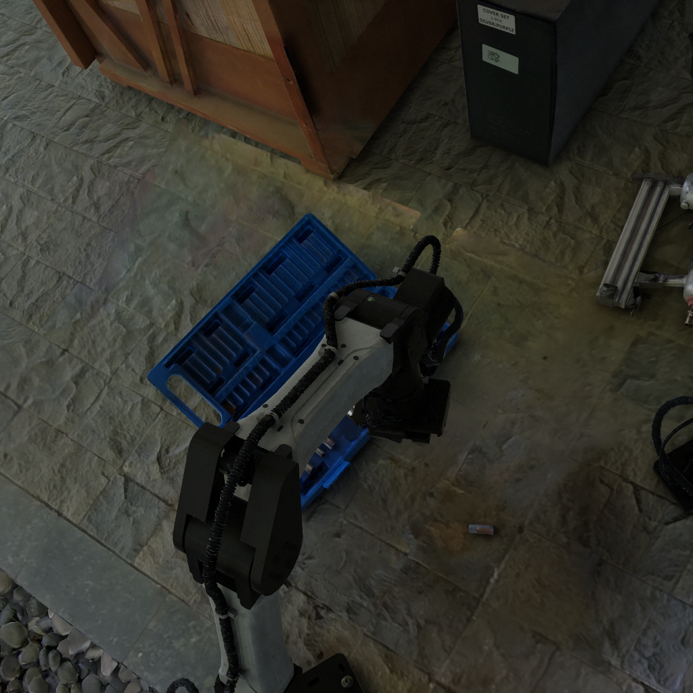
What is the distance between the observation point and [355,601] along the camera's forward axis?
1.097 metres

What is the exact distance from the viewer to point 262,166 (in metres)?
1.449

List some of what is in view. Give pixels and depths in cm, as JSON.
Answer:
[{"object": "nail gun", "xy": [618, 284], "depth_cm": 118.4}]

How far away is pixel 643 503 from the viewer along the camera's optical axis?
1076mm

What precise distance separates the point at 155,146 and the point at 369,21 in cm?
45.3

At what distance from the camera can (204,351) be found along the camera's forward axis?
1.219m

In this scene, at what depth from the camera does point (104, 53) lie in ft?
5.102

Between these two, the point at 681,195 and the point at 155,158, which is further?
the point at 155,158

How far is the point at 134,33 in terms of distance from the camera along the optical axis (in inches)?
56.40

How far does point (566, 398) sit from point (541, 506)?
14.6 centimetres

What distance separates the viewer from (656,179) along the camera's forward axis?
1237 mm

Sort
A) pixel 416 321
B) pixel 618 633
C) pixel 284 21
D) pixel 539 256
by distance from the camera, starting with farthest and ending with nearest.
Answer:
pixel 539 256 > pixel 284 21 > pixel 618 633 > pixel 416 321

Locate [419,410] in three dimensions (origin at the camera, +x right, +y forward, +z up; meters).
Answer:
(0.081, 1.005, -0.070)

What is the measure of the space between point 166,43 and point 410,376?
0.757 meters

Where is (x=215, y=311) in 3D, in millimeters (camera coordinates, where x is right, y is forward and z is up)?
(-175, 1224, 47)

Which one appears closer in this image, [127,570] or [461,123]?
[127,570]

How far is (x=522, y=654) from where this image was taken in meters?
1.025

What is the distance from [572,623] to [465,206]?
1.970ft
